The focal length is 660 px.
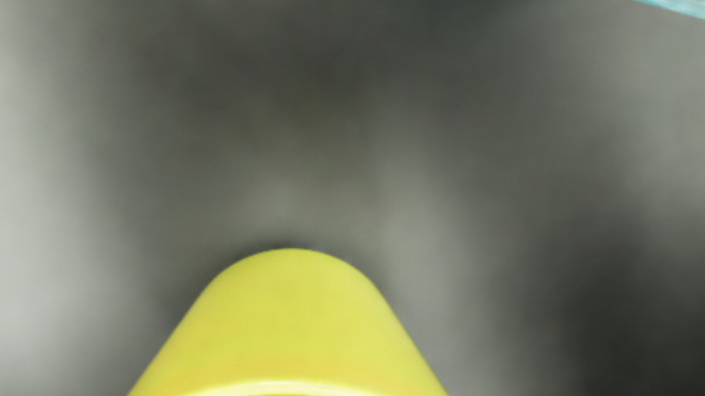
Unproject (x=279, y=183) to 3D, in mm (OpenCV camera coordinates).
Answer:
(-19, -4, 171)

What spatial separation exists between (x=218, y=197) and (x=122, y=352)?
0.174 feet

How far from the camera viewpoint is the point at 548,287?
0.185m

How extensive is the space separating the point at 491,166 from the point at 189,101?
7.9 centimetres

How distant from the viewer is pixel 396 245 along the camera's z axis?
17.8cm

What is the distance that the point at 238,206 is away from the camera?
172 mm

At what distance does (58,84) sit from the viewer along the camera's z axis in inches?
6.27

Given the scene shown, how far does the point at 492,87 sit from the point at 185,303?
99 mm

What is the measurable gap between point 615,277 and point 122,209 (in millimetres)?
134

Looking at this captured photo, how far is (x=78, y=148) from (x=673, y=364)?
0.173 meters

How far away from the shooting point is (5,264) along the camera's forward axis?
0.171m

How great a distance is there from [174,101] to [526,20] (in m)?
0.089

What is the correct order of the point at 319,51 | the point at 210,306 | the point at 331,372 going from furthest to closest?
the point at 319,51 → the point at 210,306 → the point at 331,372

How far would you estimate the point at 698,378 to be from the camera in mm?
197

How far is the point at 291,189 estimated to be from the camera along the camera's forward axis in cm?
17.2

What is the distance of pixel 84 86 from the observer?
0.160m

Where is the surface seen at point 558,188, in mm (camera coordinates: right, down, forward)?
(53, -3, 177)

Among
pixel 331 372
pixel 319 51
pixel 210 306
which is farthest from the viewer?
pixel 319 51

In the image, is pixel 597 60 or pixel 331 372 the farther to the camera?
pixel 597 60

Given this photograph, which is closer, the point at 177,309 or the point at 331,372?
the point at 331,372

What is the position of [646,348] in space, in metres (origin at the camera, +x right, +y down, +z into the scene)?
(0.081, 0.041, 0.193)

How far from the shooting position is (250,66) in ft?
0.531
